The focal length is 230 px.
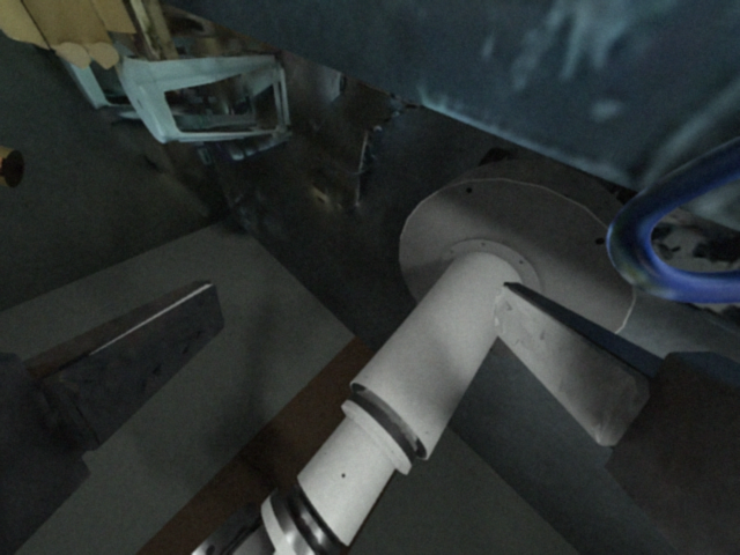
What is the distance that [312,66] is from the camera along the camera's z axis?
3.217 feet

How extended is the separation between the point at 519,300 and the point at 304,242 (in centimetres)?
201.3

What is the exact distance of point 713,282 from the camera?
0.07 metres

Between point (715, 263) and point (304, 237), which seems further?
point (304, 237)

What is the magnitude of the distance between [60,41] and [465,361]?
141.7cm

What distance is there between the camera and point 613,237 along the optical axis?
84mm

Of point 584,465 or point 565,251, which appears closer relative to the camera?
point 565,251

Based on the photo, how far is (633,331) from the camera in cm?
74.1

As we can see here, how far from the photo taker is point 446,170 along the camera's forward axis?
85.0cm

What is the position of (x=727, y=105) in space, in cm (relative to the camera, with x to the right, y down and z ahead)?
(9.6, -4.6, 6.2)

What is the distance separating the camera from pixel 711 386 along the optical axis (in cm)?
2.9

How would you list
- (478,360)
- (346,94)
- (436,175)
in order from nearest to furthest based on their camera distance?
(478,360) < (436,175) < (346,94)

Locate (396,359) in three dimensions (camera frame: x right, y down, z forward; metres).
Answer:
(0.043, 0.134, 0.380)

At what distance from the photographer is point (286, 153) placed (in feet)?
4.73

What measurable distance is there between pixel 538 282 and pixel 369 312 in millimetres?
1456

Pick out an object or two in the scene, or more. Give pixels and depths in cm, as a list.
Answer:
- pale blue-grey plastic stool (161, 76): 83.0 cm
- blue scissors (664, 279): 8.1 cm

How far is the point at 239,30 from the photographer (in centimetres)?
16.1

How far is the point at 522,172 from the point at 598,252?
0.20 metres
